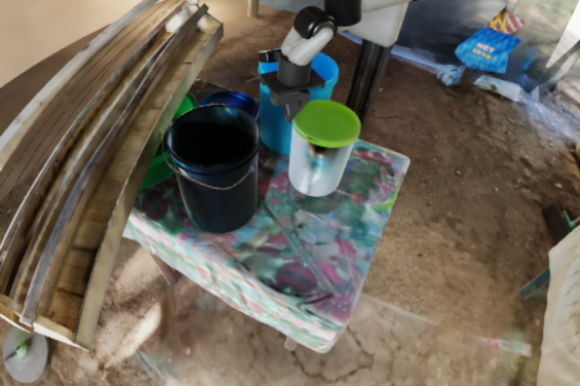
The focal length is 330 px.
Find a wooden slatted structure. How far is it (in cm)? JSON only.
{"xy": [68, 190], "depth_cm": 41.7}
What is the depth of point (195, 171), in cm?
48.7
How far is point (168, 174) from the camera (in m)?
0.67
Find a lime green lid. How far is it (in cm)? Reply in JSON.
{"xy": [330, 119], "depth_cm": 63.3}
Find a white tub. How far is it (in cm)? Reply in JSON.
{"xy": [324, 175], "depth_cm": 66.5}
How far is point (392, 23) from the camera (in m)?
0.92
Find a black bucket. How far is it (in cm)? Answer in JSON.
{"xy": [213, 198], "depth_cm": 53.8}
